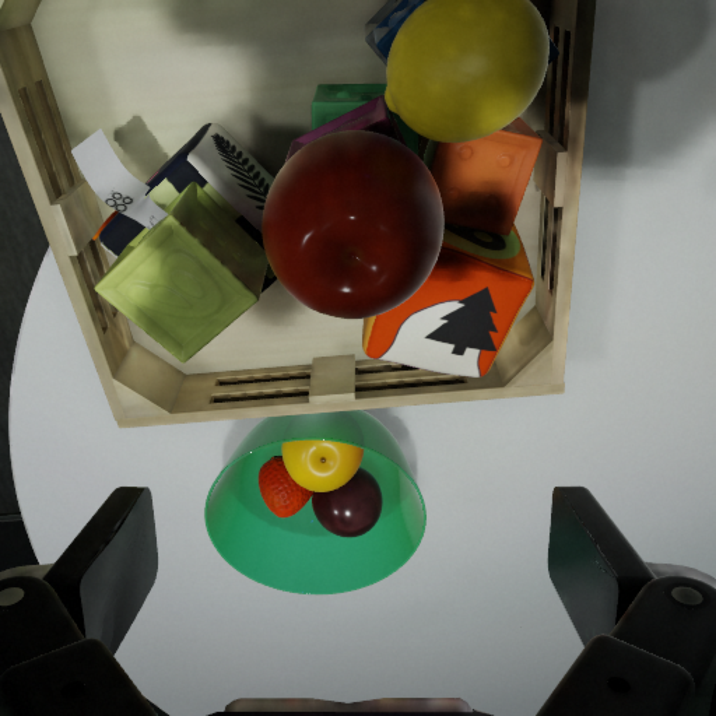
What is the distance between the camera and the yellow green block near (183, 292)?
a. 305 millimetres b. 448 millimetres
a. 305 millimetres
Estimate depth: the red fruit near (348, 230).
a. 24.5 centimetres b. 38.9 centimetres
a. 24.5 centimetres
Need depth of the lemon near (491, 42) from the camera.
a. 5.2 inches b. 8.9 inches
b. 8.9 inches
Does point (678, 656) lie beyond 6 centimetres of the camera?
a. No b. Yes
b. Yes
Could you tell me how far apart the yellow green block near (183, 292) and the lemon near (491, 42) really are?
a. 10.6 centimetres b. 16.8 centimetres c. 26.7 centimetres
b. 16.8 centimetres
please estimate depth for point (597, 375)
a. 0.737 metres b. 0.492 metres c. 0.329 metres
b. 0.492 metres
